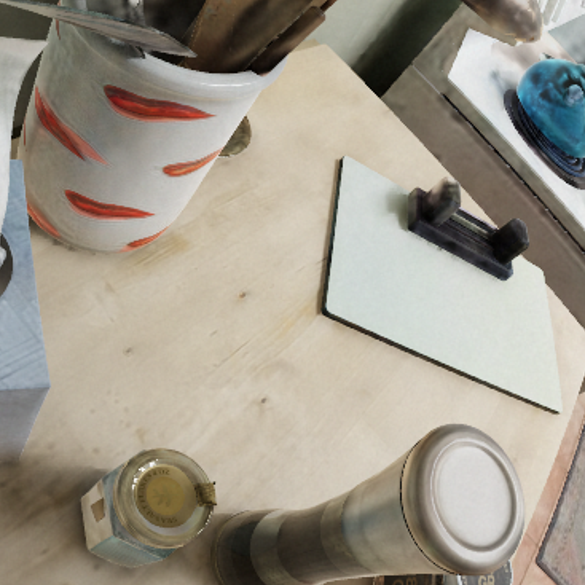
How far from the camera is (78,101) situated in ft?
0.970

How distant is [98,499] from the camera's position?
0.290 metres

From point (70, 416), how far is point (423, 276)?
357 mm

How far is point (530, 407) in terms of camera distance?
569 mm

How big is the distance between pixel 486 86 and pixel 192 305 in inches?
28.15

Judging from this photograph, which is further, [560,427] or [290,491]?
[560,427]

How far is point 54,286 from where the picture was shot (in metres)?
0.378

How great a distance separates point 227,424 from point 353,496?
0.158 meters

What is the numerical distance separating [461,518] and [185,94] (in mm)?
232

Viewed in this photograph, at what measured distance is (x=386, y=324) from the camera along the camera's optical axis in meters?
0.511

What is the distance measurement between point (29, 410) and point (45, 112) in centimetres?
17.9

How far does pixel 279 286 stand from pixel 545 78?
67.6 cm

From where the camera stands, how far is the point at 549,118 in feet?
2.892

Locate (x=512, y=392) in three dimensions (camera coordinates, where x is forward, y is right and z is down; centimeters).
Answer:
(55.4, 21.4, 10.2)

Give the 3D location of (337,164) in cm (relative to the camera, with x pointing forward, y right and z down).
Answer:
(59.9, 4.6, -13.0)

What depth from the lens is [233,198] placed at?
0.502m

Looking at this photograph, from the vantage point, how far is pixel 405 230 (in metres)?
0.591

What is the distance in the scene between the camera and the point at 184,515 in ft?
0.896

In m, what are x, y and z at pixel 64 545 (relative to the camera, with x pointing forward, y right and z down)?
(0.304, -0.128, 0.147)
